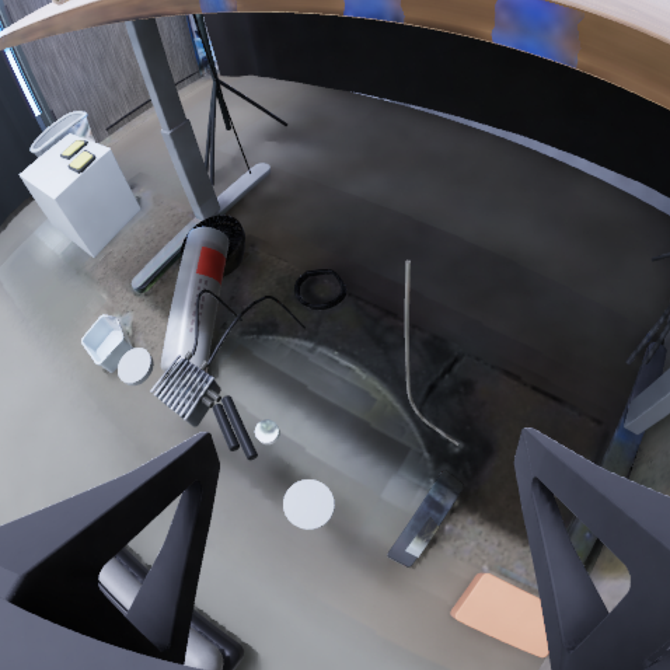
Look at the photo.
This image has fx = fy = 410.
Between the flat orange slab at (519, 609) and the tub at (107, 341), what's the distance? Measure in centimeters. 125 centimeters
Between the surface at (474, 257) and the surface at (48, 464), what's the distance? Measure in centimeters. 136 centimeters
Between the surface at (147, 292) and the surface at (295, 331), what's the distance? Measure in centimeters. 52 centimeters
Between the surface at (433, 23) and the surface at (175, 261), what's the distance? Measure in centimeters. 125 centimeters
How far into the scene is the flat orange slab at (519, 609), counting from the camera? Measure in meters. 0.62 meters
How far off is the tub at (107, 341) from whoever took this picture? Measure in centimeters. 111 centimeters
